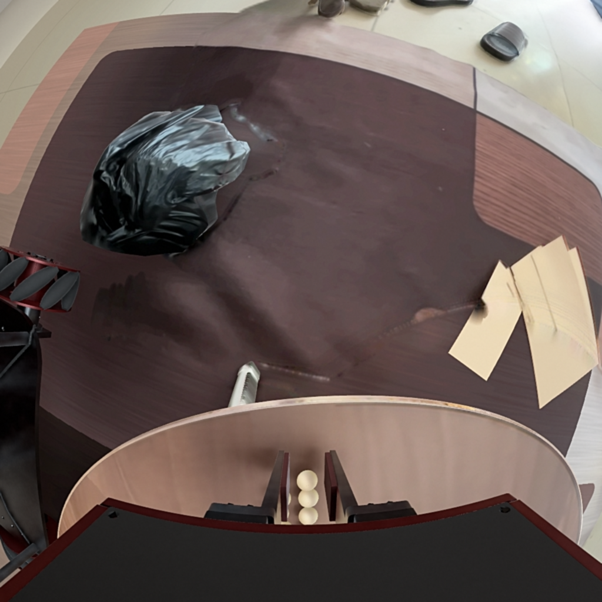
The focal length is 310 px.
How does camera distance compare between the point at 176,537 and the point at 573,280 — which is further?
the point at 573,280

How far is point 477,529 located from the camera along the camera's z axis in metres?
0.068

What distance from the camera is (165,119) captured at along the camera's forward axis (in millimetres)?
392

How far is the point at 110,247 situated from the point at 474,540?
505 millimetres

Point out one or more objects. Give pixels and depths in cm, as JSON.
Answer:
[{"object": "beige paper sheets", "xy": [545, 307], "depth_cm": 48.3}, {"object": "black plastic bag", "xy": [137, 176], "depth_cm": 35.6}, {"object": "black slipper", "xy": [498, 39], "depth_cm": 51.5}]

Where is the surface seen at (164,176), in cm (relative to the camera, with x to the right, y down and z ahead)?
(-18.1, -16.5, 35.6)

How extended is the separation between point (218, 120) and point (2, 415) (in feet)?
2.228

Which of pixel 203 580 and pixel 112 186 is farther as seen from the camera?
pixel 112 186

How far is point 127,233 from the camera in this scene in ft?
1.310

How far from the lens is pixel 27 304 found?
1.101 feet

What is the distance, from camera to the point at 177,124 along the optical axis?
1.257ft

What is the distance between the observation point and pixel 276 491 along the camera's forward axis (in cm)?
12.1

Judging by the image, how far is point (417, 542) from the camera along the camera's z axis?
69 millimetres

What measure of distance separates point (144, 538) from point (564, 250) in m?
0.783

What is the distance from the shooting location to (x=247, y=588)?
5.3 centimetres

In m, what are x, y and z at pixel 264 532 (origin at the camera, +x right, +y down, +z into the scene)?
(-0.012, 0.076, 0.080)

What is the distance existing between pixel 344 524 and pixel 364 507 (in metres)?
0.017

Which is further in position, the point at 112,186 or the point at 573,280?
the point at 573,280
